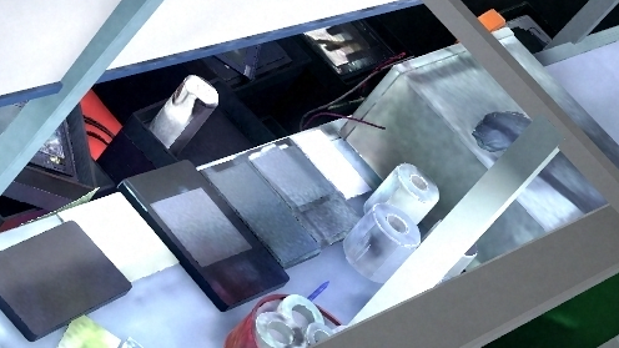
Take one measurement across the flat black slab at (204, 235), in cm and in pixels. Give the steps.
True span ≈ 25.6 cm
Edge pixels: (150, 170), (257, 298)
Apparent span = √((257 − 150)² + (298 − 170)²) = 167 px
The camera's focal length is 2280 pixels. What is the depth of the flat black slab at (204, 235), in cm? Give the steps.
Depth = focal length × true span / apparent span = 2280 × 25.6 / 167 = 349.5 cm
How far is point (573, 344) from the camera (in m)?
4.723
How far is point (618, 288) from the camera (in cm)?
500.6
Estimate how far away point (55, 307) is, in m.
3.073
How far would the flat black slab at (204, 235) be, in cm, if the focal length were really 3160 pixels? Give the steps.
Depth = focal length × true span / apparent span = 3160 × 25.6 / 167 = 484.4 cm
